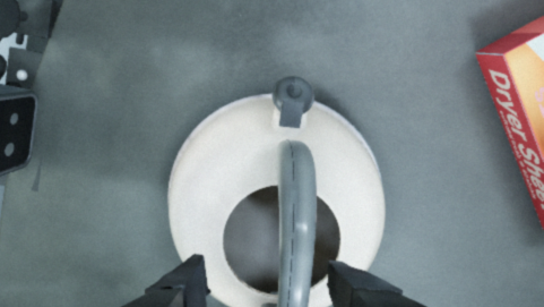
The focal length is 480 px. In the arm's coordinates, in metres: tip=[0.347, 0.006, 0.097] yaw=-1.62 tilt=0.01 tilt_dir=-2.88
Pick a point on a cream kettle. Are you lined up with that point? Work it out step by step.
Cream kettle: pixel (266, 205)
Going straight down, the gripper lands at: (263, 191)
Offset right in the picture ≈ 0.001 m
Offset up in the picture ≈ -0.009 m
Picture right, in the arm's axes = (cos(yaw), sin(yaw)) = (cos(-1.62), sin(-1.62)) = (-0.049, -0.999)
Picture up, in the arm's axes = (-sin(yaw), cos(yaw)) = (0.999, -0.049)
Move = offset right × picture right + offset up × picture up = 0.001 × (-0.049, -0.999) + (-0.009) × (0.999, -0.049) = (-0.009, -0.001) m
Target = tip + move = (0.347, 0.006) + (-0.009, -0.001) = (0.338, 0.005) m
Length of the move = √((-0.009)² + (-0.001)²) = 0.009 m
Lined up (within 0.02 m)? 0.009 < 0.02, so yes
